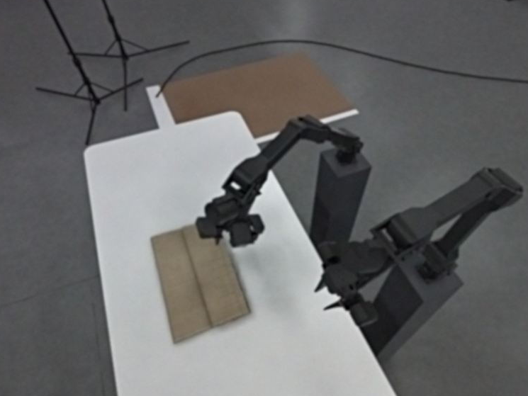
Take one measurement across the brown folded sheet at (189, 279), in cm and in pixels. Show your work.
Actual span ≈ 20.1 cm
Edge pixels: (162, 290), (232, 263)
Span in pixels = √((232 − 162)² + (290 − 263)²) = 75 px
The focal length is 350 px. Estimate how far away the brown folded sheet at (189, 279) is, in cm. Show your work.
Distance = focal length × actual span ÷ span in pixels = 350 × 20.1 ÷ 75 = 93.8 cm
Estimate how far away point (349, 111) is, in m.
2.678
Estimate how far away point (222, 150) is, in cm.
129.7
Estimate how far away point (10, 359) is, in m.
1.614
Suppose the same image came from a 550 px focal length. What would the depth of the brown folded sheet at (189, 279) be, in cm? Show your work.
Distance = focal length × actual span ÷ span in pixels = 550 × 20.1 ÷ 75 = 147.4 cm
